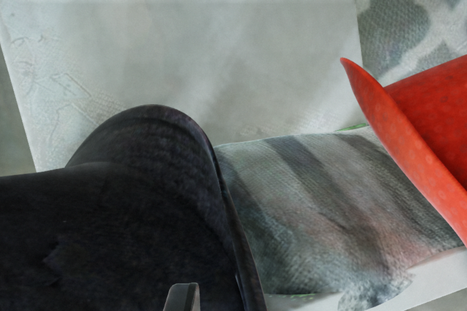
tip-to-point at (222, 8) offset ... Left: 2.1 inches, up: 2.7 inches, forward: 13.5 inches.
the point at (79, 243) separation from fingertips ... 5.5 inches.
fingertips to the point at (317, 151) ... 8.6 inches.
